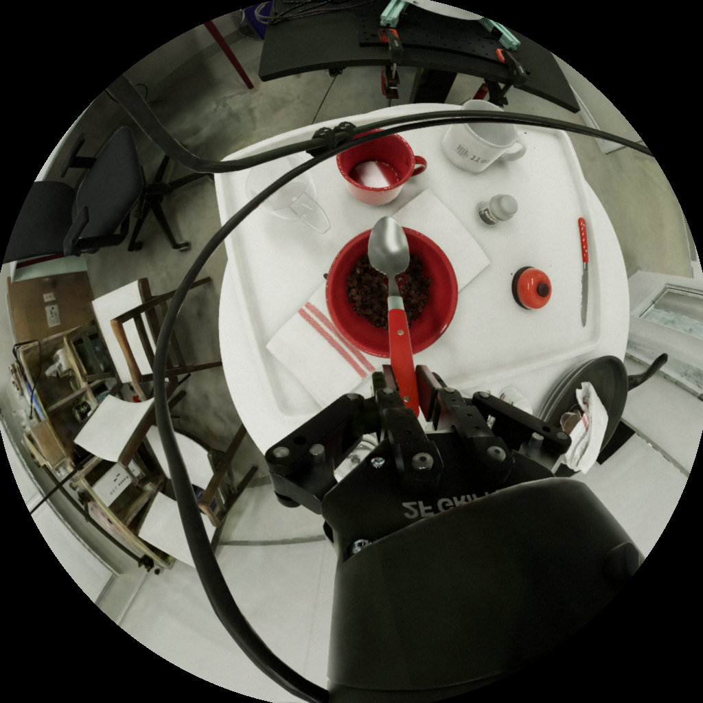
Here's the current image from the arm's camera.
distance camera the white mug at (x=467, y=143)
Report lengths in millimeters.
The camera is 214 millimetres from the white mug at (x=467, y=143).
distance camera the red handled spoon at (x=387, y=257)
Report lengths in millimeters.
The camera is 225 millimetres from the red handled spoon at (x=387, y=257).
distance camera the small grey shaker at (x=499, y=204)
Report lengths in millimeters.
The camera is 240 millimetres from the small grey shaker at (x=499, y=204).
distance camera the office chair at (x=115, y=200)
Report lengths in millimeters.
The camera is 520 millimetres from the office chair at (x=115, y=200).
